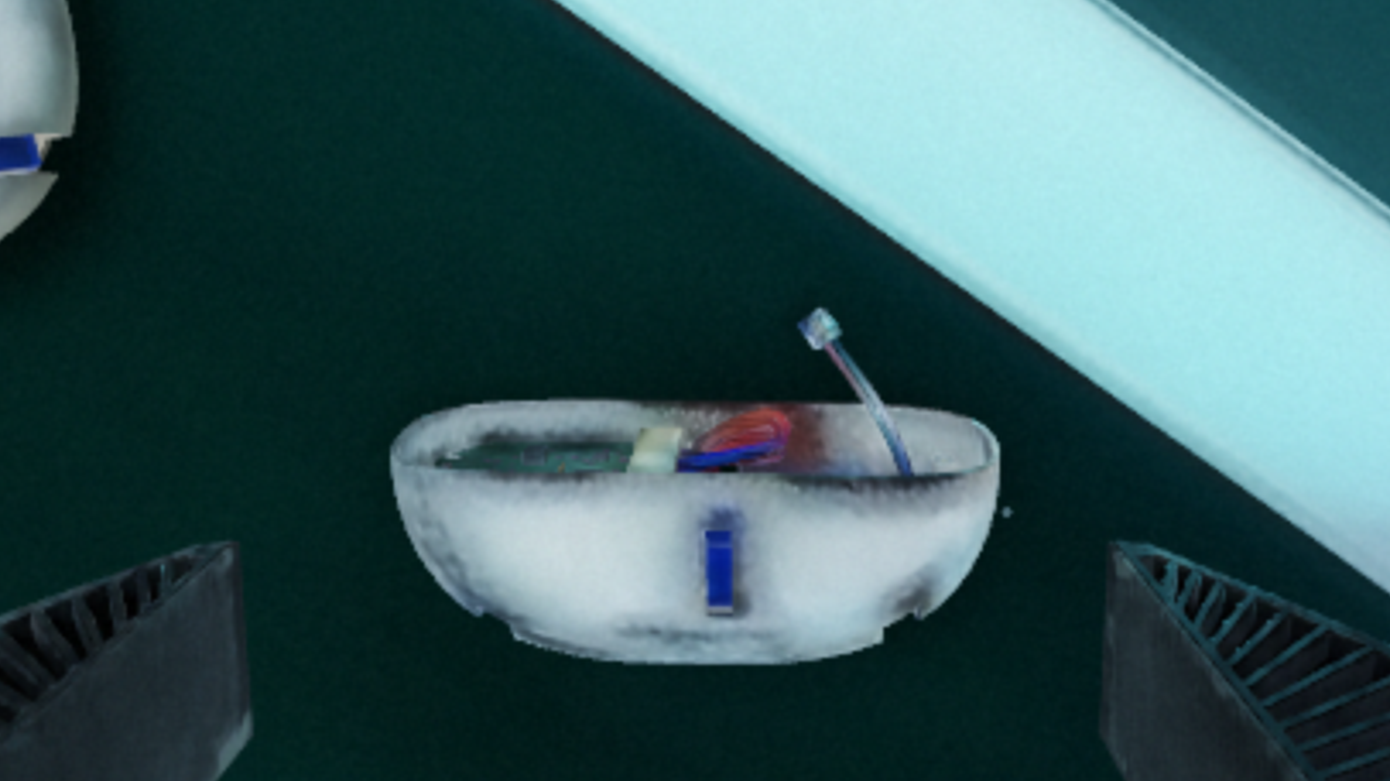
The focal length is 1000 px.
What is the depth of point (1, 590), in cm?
18.6
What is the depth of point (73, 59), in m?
0.16
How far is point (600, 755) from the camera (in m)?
0.19
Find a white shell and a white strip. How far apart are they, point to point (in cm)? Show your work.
White shell: at (617, 491), depth ≈ 14.9 cm
White strip: at (1319, 375), depth ≈ 17.6 cm
Gap in the image plane ≈ 12.1 cm
Depth gap = 17.6 − 14.9 = 2.7 cm
Total distance = √(gap in the image plane² + depth gap²) = √(12.1² + 2.7²) = 12.4 cm
